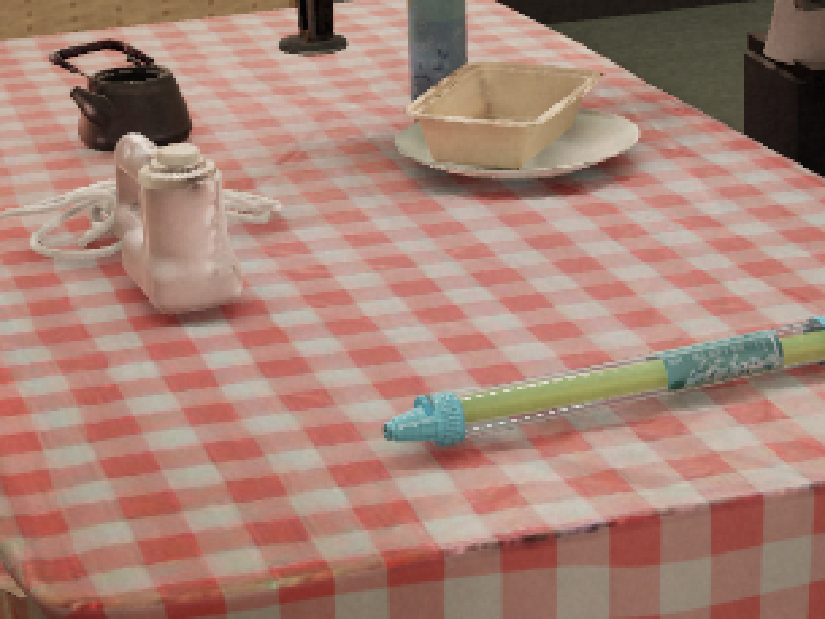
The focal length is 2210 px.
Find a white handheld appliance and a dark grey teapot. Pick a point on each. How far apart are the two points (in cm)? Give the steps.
White handheld appliance: at (158, 204), depth ≈ 150.7 cm
Dark grey teapot: at (114, 109), depth ≈ 192.5 cm
Offset in the image plane ≈ 12.6 cm
Depth offset = 192.5 - 150.7 = 41.8 cm
Straight-line distance = √(offset in the image plane² + depth offset²) = √(12.6² + 41.8²) = 43.7 cm
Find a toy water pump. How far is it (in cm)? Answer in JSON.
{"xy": [793, 341], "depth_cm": 136.1}
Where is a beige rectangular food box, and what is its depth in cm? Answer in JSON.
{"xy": [480, 95], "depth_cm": 192.8}
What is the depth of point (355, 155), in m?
1.90
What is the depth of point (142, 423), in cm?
134.8
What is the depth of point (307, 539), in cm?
118.3
